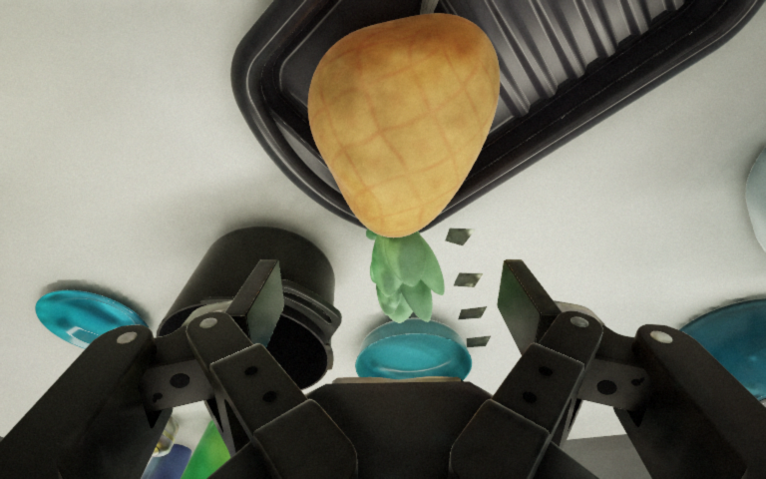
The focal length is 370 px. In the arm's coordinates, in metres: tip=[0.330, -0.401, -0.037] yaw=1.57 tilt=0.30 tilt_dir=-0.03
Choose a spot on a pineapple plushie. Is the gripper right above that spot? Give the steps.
Pineapple plushie: pixel (412, 74)
Spot straight below the gripper: (389, 223)
Offset right in the image: about 0.008 m
Offset up in the image: about 0.066 m
Image right, in the arm's axes = (cos(yaw), sin(yaw)) = (cos(1.57), sin(1.57)) = (0.001, 1.000)
Image up, in the arm's axes = (-sin(yaw), cos(yaw)) = (-1.000, 0.001)
Move = offset right * image right + offset up * image up = 0.008 * (0.001, 1.000) + 0.066 * (-1.000, 0.001) = (-0.066, 0.008) m
Goal = tip + move = (0.330, -0.401) + (-0.066, 0.008) = (0.264, -0.393) m
Length of the move = sqrt((-0.066)^2 + 0.008^2) = 0.066 m
Lined up (within 0.02 m)? 0.066 >= 0.02, so no
